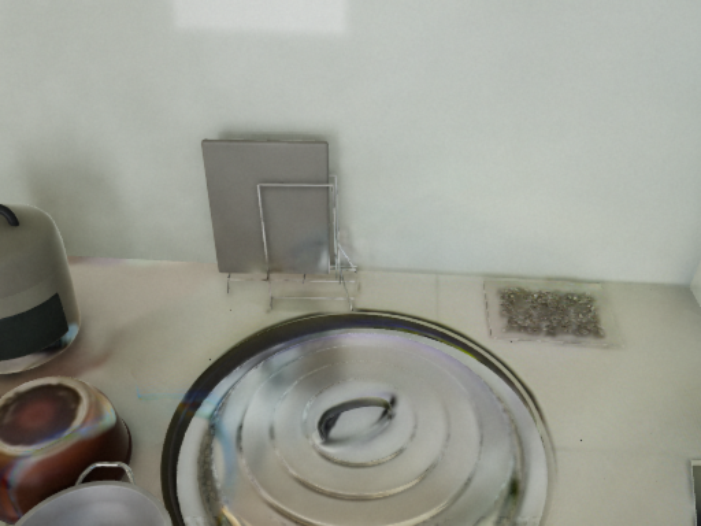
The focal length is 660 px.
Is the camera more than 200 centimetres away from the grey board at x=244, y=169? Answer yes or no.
no
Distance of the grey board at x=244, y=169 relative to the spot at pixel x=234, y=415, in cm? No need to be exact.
45 centimetres
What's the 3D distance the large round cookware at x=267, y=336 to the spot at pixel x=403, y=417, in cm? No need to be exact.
35 centimetres
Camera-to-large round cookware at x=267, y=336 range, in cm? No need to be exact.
124 centimetres
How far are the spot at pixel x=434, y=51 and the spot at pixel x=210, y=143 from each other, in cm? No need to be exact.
43 centimetres
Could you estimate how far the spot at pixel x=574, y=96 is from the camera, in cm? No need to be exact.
116 centimetres
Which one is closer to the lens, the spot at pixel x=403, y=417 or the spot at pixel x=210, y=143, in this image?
the spot at pixel x=403, y=417
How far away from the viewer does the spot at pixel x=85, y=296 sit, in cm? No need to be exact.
134 centimetres
